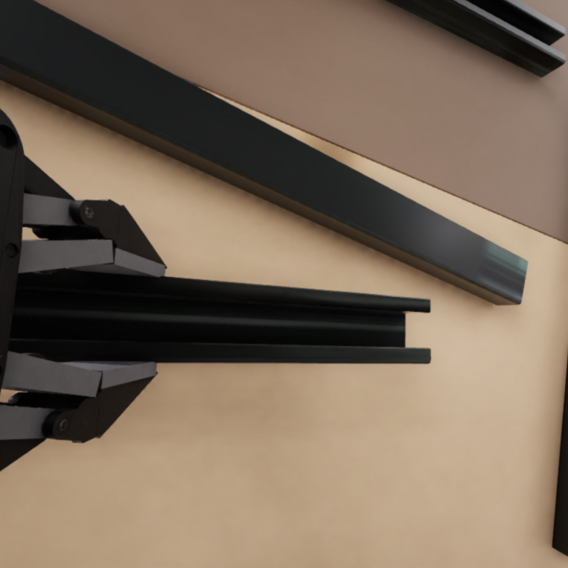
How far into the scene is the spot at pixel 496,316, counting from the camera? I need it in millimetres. That's 306 millimetres.
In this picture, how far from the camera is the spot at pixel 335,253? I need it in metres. Around 0.255 metres.
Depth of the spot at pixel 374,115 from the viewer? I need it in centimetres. Roughly 27.9 centimetres.
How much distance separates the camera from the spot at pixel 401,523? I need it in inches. Roughly 10.0 inches.
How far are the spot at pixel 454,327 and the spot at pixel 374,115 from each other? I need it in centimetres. About 18.2 centimetres, straight-line.
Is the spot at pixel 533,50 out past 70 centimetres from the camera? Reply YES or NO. NO
